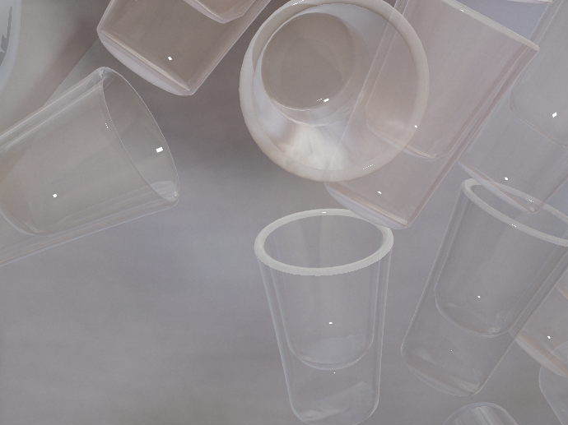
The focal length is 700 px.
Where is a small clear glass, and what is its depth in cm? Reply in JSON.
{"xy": [303, 265], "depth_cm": 18.6}
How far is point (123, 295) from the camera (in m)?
0.188
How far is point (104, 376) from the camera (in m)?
0.196
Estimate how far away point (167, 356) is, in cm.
19.6
